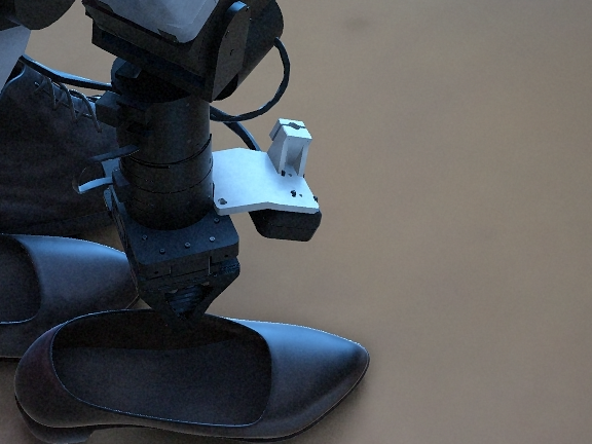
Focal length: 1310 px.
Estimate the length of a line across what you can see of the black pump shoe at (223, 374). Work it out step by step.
Physical size ≈ 24.8 cm
Edges: (14, 376), (364, 374)
Size in pixels = sqrt((364 - 14)^2 + (376 - 374)^2) = 350 px
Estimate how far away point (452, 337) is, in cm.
97.5
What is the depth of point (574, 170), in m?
1.070
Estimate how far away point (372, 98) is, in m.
1.101
